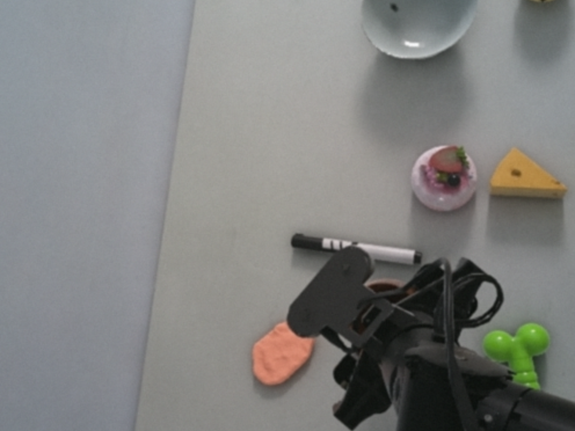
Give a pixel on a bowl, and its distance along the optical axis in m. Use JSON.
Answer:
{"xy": [405, 2], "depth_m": 0.696}

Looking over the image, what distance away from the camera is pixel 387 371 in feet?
1.246

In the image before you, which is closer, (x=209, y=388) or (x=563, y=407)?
(x=563, y=407)

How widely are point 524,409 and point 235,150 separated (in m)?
0.524

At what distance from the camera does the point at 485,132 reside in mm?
651

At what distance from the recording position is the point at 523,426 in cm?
27.1

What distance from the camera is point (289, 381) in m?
0.653

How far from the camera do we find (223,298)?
0.699 m

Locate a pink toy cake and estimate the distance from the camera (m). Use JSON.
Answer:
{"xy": [451, 183], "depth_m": 0.599}

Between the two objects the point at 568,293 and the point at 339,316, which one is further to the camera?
the point at 568,293

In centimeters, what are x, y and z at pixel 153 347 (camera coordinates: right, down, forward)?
(-16.7, 16.4, 71.1)

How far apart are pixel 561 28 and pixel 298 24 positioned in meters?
0.308

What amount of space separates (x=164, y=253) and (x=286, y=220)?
168 mm

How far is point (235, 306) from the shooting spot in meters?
0.691

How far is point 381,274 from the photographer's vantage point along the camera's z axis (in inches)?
25.57

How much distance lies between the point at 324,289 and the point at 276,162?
320mm

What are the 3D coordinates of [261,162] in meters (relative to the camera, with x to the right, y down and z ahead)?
(-0.033, -0.066, 0.723)

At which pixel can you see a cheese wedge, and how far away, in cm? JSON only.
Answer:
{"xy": [511, 179], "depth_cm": 59.9}

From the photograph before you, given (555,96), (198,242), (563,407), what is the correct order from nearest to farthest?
(563,407) < (555,96) < (198,242)

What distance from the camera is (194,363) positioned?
0.691 m
